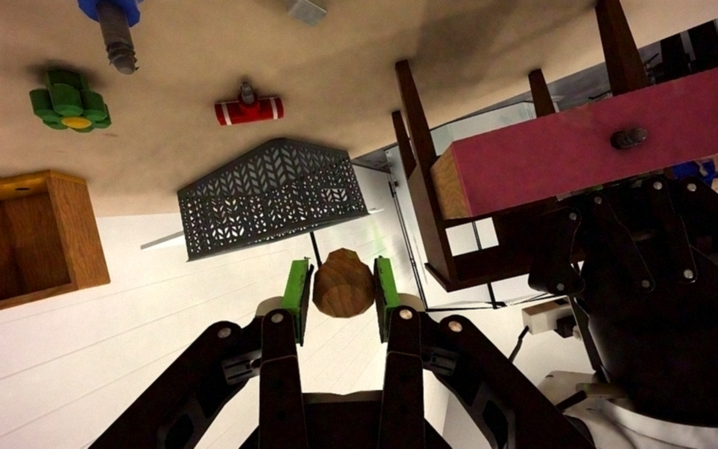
Prompt: Which is closer, the blue knob near (116, 25) or the green knob near (76, 97), to the gripper fingertips?
Response: The blue knob

Prompt: How far is the fingertip position from the wide drawer near (688, 106)?
Response: 238 mm

Prompt: so is the grey plastic basket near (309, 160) left of the tool tip or what
Reply YES or NO.
Response: YES

Prompt: How far should the end effector advance along its axis to be level with the grey plastic basket?
Response: 304 mm

